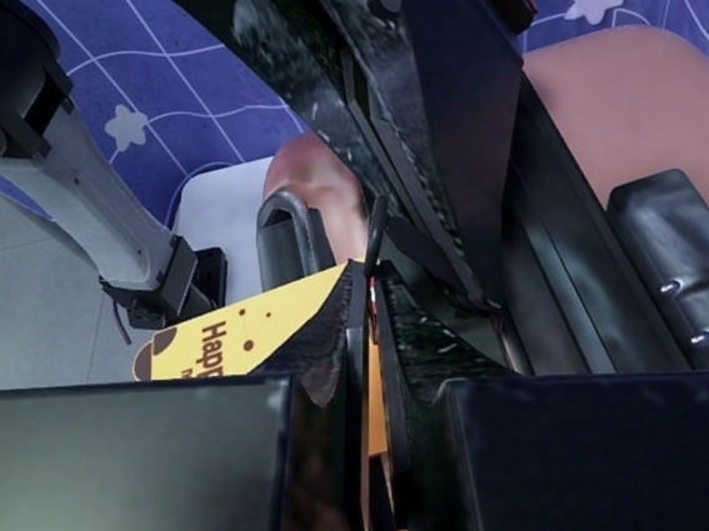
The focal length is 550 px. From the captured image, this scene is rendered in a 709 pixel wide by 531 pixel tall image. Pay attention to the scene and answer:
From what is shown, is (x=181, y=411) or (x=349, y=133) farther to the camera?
(x=349, y=133)

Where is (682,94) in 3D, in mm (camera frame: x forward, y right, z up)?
(205, 123, 64)

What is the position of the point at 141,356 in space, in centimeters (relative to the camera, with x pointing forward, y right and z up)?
(20.6, -7.8, -3.3)

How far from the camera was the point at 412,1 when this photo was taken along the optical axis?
118 millimetres

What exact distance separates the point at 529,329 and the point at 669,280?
4.2cm

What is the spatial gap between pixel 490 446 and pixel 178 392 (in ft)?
0.063

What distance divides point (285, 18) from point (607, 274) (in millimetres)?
122

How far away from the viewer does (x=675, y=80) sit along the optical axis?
209 millimetres

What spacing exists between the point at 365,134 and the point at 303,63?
0.022 meters

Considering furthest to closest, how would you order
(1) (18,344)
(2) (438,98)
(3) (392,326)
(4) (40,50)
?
(1) (18,344)
(4) (40,50)
(2) (438,98)
(3) (392,326)

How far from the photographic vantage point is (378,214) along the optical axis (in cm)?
11.7

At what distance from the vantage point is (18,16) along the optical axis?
348 mm

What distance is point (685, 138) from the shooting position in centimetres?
19.4

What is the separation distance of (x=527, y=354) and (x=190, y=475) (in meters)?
0.150

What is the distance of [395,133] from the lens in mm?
130

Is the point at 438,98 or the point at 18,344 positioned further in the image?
the point at 18,344

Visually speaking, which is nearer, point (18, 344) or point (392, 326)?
point (392, 326)

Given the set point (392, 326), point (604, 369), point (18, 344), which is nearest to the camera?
point (392, 326)

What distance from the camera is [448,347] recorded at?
87mm

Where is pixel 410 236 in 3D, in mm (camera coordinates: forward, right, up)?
(126, 13, 7)

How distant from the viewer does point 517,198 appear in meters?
0.195

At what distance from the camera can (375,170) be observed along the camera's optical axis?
5.34 inches
